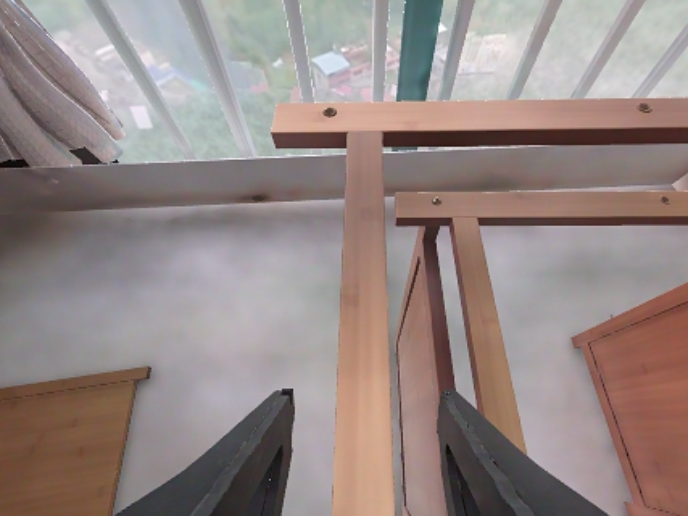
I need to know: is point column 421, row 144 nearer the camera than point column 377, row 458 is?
No
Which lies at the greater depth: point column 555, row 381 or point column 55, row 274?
Point column 55, row 274
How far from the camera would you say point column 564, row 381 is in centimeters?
Approx. 45.1 cm
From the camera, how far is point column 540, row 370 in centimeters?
Approx. 46.1 cm
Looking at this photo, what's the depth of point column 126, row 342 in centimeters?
Approx. 53.1 cm
